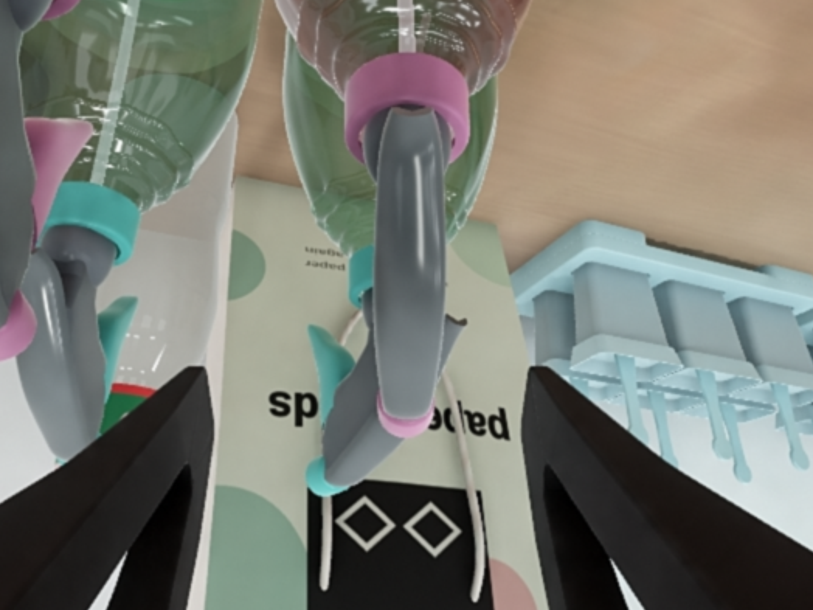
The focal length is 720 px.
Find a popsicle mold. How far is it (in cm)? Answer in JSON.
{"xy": [626, 292], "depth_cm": 46.1}
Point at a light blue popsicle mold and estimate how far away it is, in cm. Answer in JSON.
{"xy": [736, 280], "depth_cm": 48.2}
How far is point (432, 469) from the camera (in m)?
0.339
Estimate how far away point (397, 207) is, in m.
0.135
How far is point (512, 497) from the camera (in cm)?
34.5
